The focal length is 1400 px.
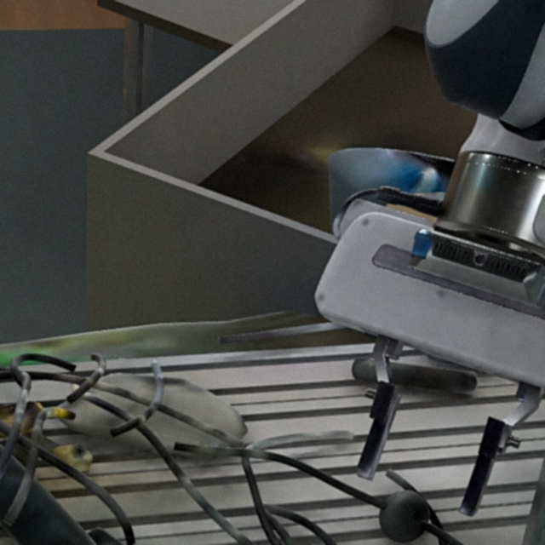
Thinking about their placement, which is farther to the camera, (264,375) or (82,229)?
(82,229)

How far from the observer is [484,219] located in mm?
851

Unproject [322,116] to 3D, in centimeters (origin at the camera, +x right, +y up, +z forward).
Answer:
(5.8, 18.2, 163.6)

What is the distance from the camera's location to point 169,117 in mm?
1376

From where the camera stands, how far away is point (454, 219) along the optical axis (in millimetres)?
865

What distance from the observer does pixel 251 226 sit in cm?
122.1

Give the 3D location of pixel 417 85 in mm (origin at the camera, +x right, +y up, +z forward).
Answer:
(179, 230, 1723)

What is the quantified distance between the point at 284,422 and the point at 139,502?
12.8 cm

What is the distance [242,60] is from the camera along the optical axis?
4.870 ft

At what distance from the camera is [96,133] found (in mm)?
2680

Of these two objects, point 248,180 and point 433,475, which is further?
point 248,180

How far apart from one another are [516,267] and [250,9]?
4.688 ft

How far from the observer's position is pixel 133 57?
7.460 feet

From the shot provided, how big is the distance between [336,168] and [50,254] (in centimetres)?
109.6

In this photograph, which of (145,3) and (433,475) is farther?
(145,3)

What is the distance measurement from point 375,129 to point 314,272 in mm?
448

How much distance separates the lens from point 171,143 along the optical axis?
4.588 ft
